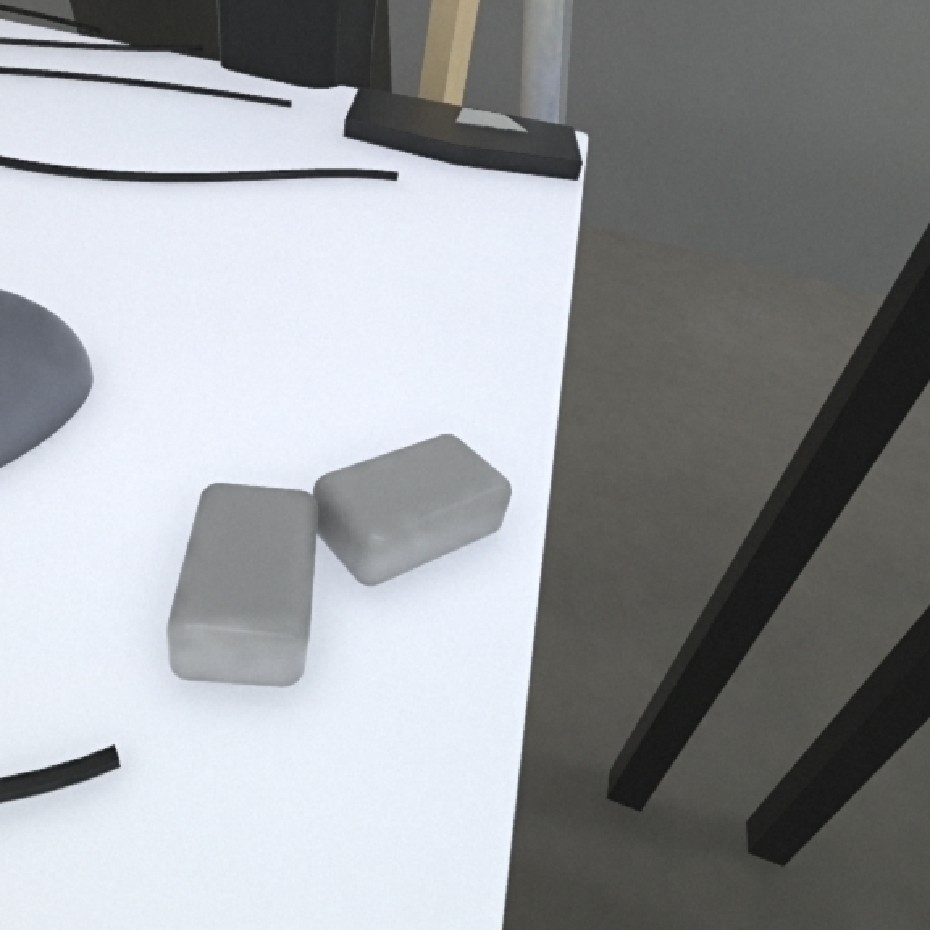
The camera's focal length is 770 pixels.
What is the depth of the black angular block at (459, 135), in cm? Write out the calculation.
True size ~ 12.4 cm
Edge pixels: (346, 114), (581, 158)
Apparent size = sqrt((581 - 346)**2 + (158 - 114)**2) = 239 px
Distance from the camera = focal length * true size / apparent size = 770 * 12.4 / 239 = 39.9 cm
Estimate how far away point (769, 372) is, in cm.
181.1
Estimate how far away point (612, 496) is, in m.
1.356
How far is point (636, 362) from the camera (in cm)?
176.3
